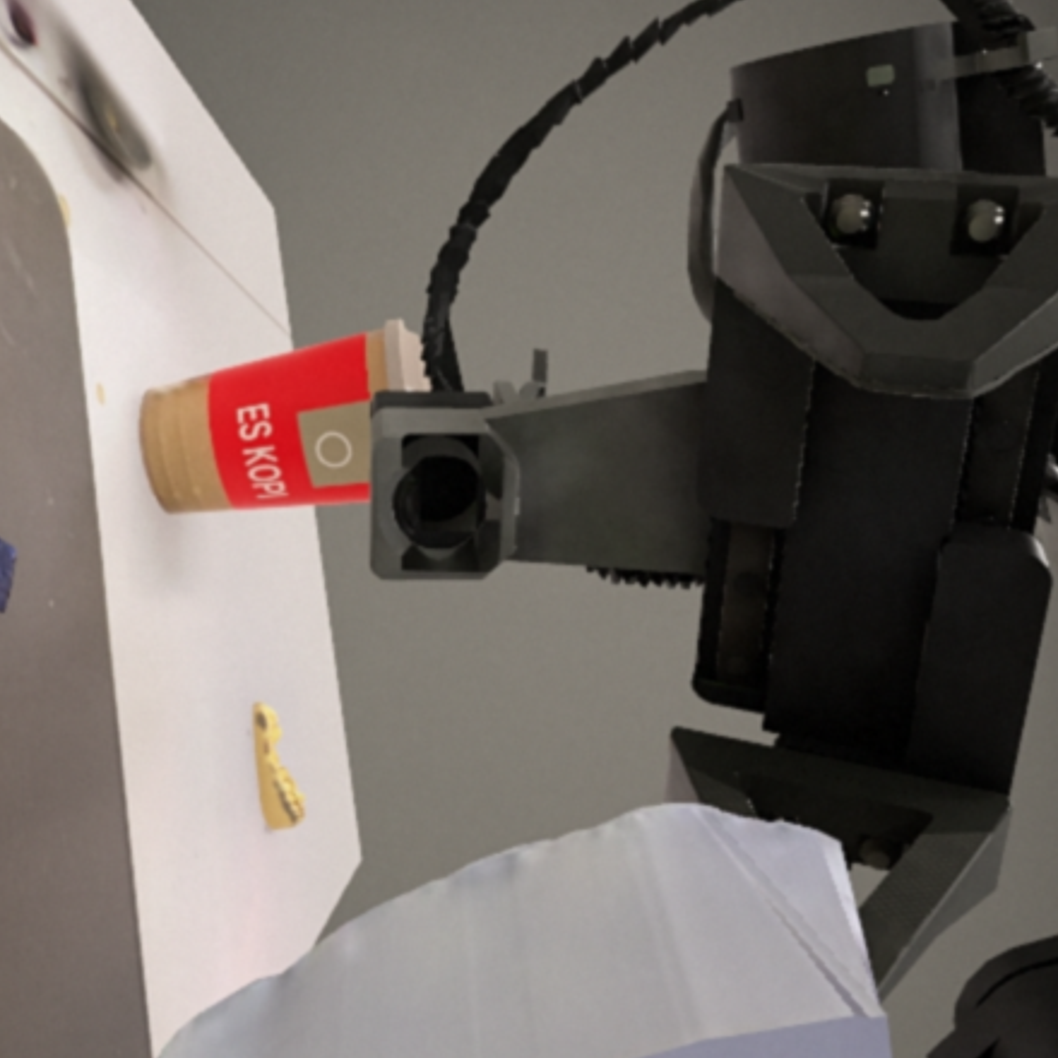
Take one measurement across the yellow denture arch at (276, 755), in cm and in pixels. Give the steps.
True size ~ 6.6 cm
Edges: (270, 706), (286, 829)
Size in pixels = sqrt((286 - 270)**2 + (829 - 706)**2) = 124 px
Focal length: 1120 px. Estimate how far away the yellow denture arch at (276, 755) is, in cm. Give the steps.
Distance from the camera = focal length * true size / size in pixels = 1120 * 6.6 / 124 = 59.6 cm
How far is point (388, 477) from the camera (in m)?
0.231
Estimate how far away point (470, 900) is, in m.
0.082
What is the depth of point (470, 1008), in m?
0.072
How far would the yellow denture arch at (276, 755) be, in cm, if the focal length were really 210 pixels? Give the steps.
Distance from the camera = focal length * true size / size in pixels = 210 * 6.6 / 124 = 11.2 cm
